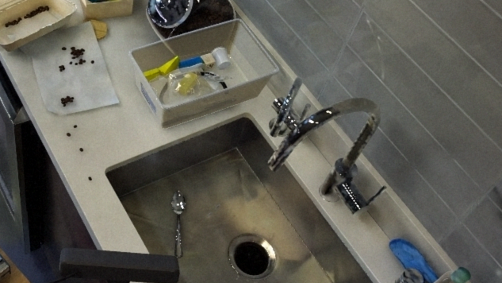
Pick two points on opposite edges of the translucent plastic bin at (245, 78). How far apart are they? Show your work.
True span: about 33.1 cm
Edge pixels: (140, 92), (265, 50)
Span in pixels = sqrt((265 - 140)^2 + (92 - 50)^2) = 132 px
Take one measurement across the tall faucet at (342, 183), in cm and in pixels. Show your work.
True span: about 10.9 cm
Edge pixels: (328, 173), (370, 203)
Span in pixels = sqrt((370 - 328)^2 + (203 - 173)^2) = 52 px
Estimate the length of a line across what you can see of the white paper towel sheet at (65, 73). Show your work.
True span: about 18.2 cm
Edge pixels: (38, 83), (103, 60)
Span in pixels = sqrt((103 - 38)^2 + (83 - 60)^2) = 69 px
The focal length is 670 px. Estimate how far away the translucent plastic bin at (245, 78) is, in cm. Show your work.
Distance = focal length * true span / span in pixels = 670 * 33.1 / 132 = 168.0 cm
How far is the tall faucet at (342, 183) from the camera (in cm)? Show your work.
Distance = focal length * true span / span in pixels = 670 * 10.9 / 52 = 140.4 cm
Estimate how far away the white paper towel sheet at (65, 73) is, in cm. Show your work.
Distance = focal length * true span / span in pixels = 670 * 18.2 / 69 = 176.7 cm
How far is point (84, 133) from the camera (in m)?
1.597
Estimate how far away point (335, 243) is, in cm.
153.2
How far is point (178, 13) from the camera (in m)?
1.677
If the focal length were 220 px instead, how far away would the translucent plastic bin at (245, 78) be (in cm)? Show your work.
Distance = focal length * true span / span in pixels = 220 * 33.1 / 132 = 55.2 cm
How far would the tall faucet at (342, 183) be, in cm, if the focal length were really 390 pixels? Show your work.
Distance = focal length * true span / span in pixels = 390 * 10.9 / 52 = 81.8 cm
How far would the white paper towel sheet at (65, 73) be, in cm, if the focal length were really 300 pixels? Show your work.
Distance = focal length * true span / span in pixels = 300 * 18.2 / 69 = 79.1 cm
